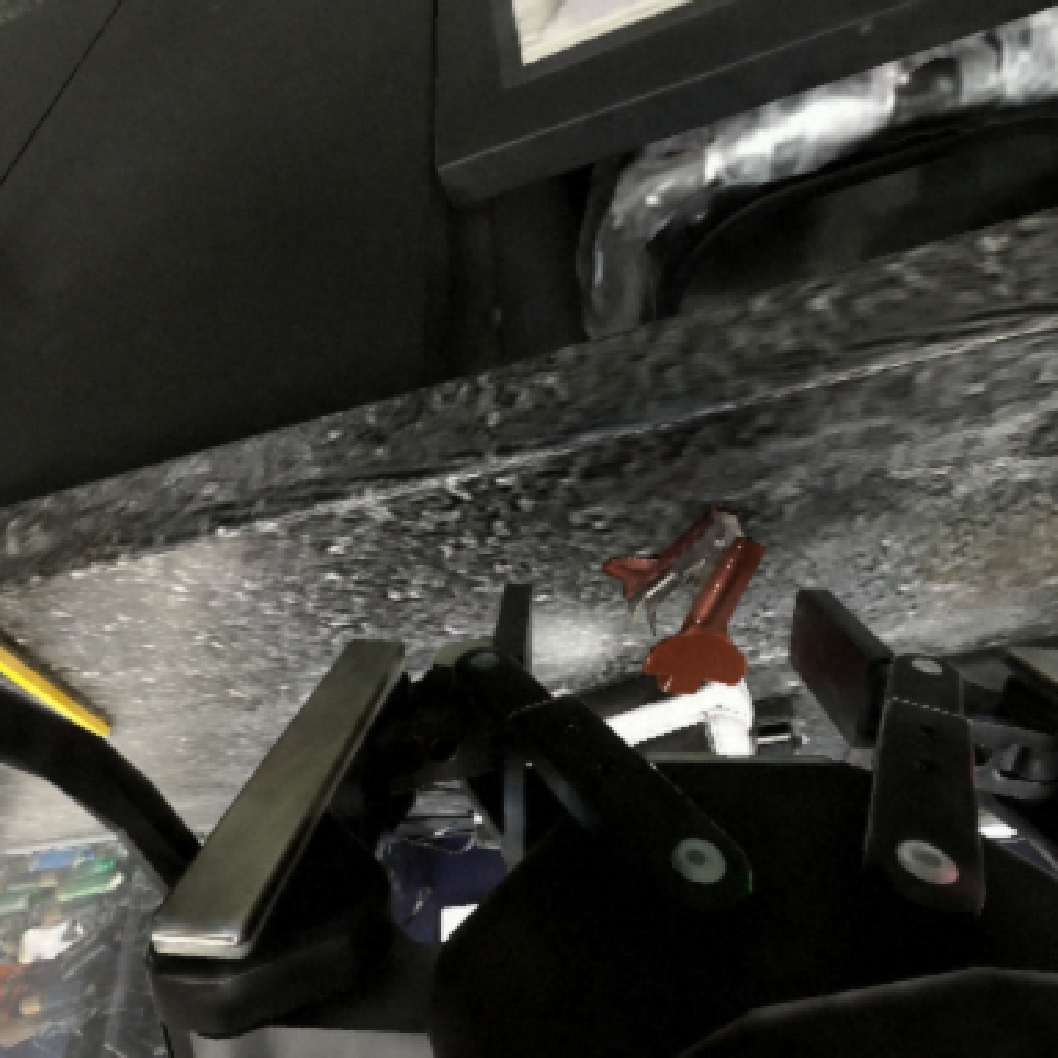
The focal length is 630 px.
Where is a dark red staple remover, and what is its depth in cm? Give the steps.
Location: (717, 566)
Endpoints: (676, 540), (735, 685)
Apparent size = sqrt((735 - 676)**2 + (685 - 540)**2) = 157 px
Real size ~ 4.9 cm
Depth = focal length * real size / apparent size = 630 * 4.9 / 157 = 19.7 cm
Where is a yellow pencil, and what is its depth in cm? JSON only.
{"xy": [61, 698], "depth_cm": 25.7}
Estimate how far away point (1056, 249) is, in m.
0.151
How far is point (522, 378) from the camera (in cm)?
17.8
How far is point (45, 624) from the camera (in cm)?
21.5
